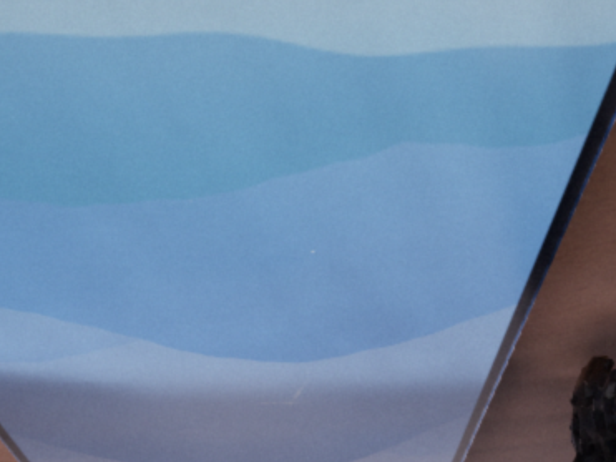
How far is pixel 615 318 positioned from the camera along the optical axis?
0.113 meters

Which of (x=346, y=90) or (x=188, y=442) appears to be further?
(x=188, y=442)

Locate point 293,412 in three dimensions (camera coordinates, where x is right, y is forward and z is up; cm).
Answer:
(-0.2, 11.7, -2.7)

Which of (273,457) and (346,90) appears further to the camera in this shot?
(273,457)

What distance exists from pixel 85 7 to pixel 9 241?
3.2 cm

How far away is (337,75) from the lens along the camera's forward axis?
6.4 centimetres

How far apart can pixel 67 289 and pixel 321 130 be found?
0.123 feet

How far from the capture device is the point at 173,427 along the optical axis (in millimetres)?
120

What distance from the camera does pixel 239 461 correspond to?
132 millimetres

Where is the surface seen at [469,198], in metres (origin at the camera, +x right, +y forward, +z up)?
(0.016, 0.078, 0.003)

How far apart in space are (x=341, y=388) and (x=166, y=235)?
0.042m

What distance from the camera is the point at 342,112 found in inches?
2.66

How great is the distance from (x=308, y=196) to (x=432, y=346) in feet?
0.115

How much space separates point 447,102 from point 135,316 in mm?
47

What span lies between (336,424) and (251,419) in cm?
1.3

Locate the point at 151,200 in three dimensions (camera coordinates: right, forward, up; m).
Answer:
(-0.015, 0.076, 0.003)

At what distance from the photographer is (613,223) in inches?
3.73

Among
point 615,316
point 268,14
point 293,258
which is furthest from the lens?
point 615,316

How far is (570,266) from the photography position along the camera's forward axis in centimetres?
10.2

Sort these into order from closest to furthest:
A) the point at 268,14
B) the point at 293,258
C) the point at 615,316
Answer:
the point at 268,14 < the point at 293,258 < the point at 615,316

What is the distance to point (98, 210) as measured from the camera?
77mm

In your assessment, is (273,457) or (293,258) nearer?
(293,258)

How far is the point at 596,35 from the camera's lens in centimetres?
6.2
